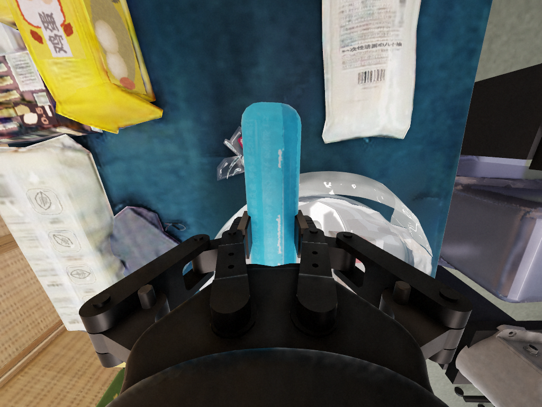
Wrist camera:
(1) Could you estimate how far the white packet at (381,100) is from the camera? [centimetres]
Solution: 26.3 centimetres.
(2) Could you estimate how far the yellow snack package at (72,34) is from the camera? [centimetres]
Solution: 19.7 centimetres.
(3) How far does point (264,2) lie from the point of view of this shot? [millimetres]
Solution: 243 millimetres.
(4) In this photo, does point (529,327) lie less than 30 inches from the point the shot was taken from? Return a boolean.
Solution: True
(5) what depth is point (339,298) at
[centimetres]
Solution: 6.7 centimetres.
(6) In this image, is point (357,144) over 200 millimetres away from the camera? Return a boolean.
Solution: True
